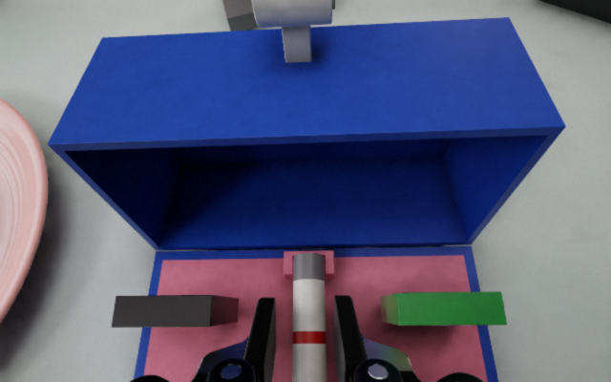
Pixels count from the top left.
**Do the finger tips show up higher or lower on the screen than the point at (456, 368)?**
higher

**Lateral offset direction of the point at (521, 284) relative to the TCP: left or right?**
right

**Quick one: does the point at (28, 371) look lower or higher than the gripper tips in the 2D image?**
lower

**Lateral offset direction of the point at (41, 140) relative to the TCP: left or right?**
left

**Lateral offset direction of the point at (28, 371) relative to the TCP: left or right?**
left

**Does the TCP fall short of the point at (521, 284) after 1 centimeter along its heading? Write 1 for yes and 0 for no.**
1

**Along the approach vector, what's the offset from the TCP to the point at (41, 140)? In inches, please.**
3.6

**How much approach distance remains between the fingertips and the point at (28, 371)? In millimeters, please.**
15

